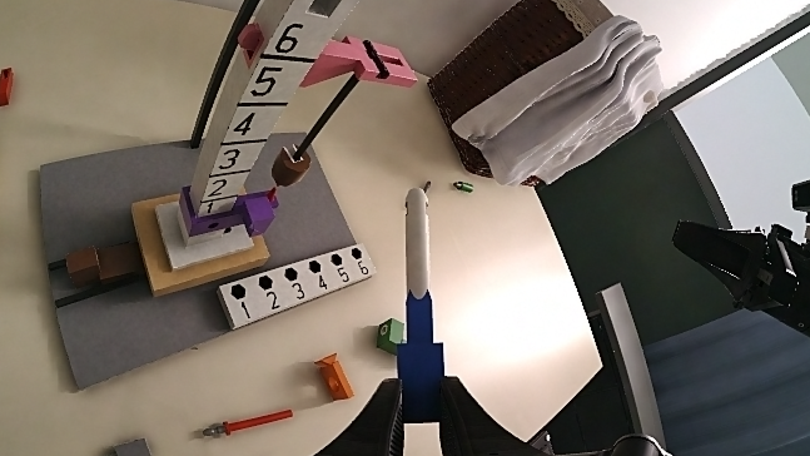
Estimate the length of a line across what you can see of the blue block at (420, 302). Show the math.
Real span ~ 8.6 cm
Opposite edges: (420, 189), (420, 423)
Apparent span = 423 - 189 = 234 px
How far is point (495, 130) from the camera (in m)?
0.483
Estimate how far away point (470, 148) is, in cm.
60.6
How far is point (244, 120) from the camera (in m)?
0.142
